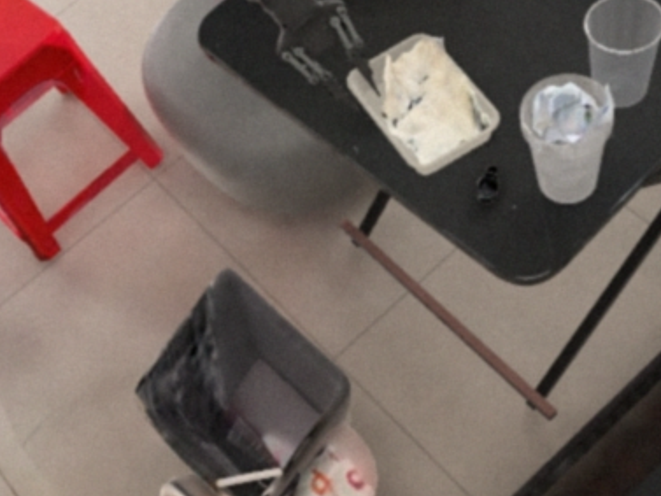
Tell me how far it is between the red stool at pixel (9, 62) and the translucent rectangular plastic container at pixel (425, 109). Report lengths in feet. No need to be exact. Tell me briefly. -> Roughly 3 feet.
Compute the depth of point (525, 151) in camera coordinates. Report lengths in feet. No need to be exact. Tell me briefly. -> Roughly 4 feet from the viewpoint.
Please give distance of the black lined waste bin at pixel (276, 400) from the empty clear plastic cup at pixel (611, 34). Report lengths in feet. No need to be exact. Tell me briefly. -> That's roughly 3 feet.
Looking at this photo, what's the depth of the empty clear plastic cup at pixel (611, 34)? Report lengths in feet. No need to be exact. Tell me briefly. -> Approximately 4 feet.
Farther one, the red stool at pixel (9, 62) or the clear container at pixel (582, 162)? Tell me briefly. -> The red stool is the farther one.
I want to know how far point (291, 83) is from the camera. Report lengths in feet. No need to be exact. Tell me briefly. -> 4 feet or so.
